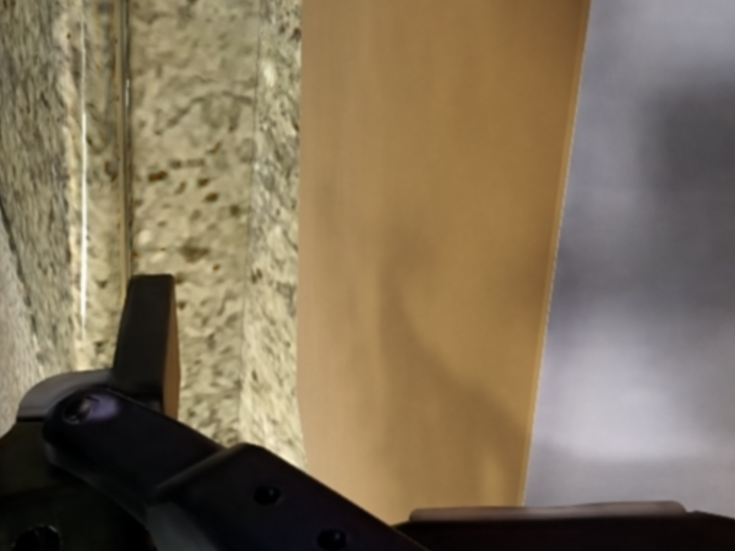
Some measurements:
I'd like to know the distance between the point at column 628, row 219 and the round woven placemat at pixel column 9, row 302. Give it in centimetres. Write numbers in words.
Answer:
seventy-one centimetres
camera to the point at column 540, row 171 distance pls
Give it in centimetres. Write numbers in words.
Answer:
twelve centimetres
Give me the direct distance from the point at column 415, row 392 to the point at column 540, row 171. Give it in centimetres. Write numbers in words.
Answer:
nine centimetres
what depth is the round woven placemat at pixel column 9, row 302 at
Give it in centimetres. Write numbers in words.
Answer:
seventy-five centimetres
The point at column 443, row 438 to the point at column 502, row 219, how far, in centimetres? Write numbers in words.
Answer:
six centimetres
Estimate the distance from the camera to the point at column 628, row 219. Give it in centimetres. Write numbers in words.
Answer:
twelve centimetres
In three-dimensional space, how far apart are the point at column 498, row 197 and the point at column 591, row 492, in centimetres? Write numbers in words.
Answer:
four centimetres
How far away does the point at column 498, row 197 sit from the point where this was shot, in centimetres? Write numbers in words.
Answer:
fourteen centimetres
